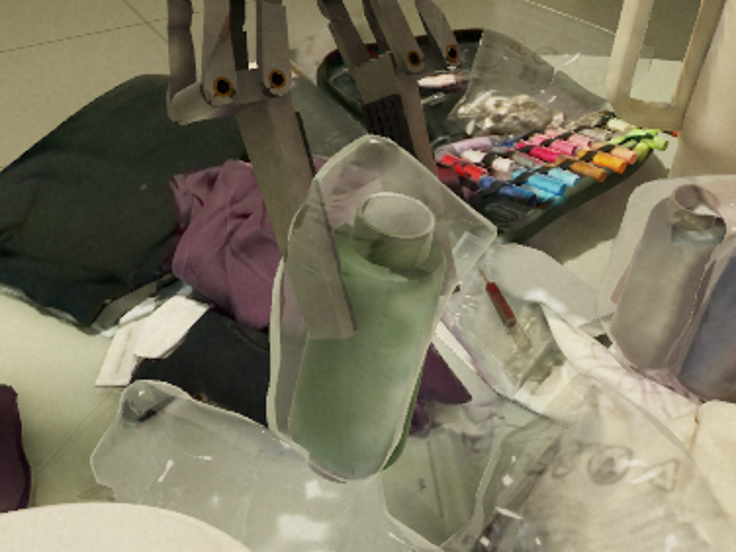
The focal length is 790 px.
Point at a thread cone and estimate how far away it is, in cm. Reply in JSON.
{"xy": [660, 273], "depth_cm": 44.0}
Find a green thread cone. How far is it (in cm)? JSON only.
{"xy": [322, 400], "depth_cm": 27.1}
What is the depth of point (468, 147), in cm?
68.8
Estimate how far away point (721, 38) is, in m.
0.50
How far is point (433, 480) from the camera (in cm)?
45.0
